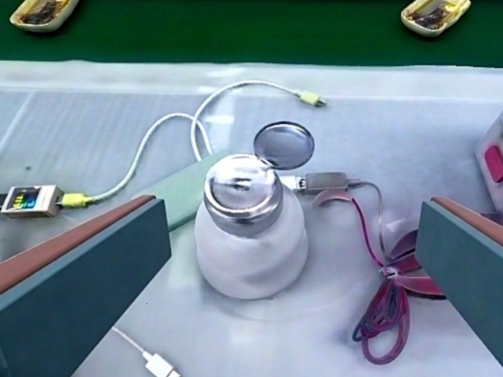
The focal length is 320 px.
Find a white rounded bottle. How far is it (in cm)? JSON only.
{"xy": [247, 258], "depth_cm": 19.9}
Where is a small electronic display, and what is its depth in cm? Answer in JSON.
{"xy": [34, 207], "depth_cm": 26.8}
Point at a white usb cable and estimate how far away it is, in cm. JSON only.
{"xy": [81, 199], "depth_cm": 27.5}
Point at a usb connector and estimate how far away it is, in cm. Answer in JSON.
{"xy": [309, 185], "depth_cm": 28.1}
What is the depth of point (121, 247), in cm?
7.3
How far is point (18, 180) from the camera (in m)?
0.295
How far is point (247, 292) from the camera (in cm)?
23.2
